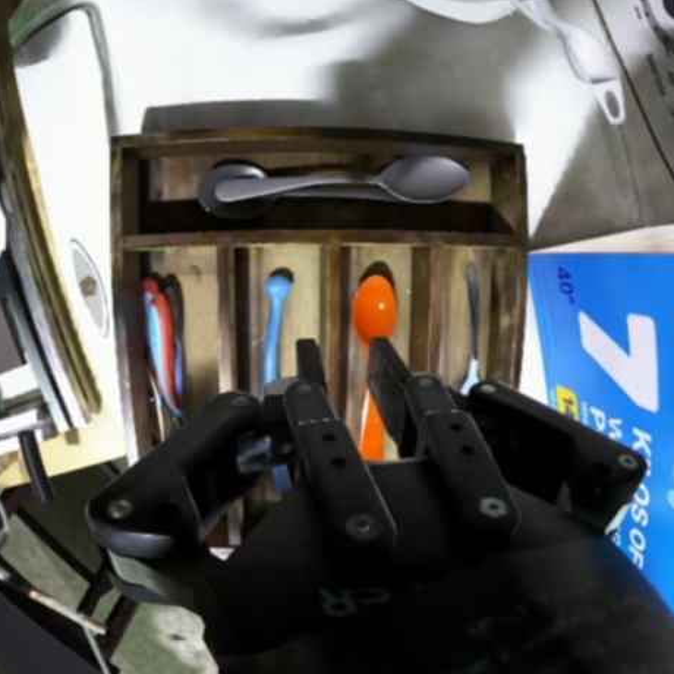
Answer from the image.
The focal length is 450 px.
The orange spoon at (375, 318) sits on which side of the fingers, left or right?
Right
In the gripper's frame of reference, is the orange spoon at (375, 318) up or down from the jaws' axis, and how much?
3.9 centimetres down
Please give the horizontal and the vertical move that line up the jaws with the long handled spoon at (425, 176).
9.3 centimetres to the right, 6.6 centimetres up
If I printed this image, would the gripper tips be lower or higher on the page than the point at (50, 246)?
Lower
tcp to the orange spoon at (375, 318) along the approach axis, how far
About 15.0 centimetres
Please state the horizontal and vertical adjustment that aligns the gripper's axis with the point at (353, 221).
3.7 centimetres to the right, 3.0 centimetres up
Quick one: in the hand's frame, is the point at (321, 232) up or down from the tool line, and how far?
2.9 centimetres up
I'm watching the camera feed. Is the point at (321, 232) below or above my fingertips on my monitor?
Above
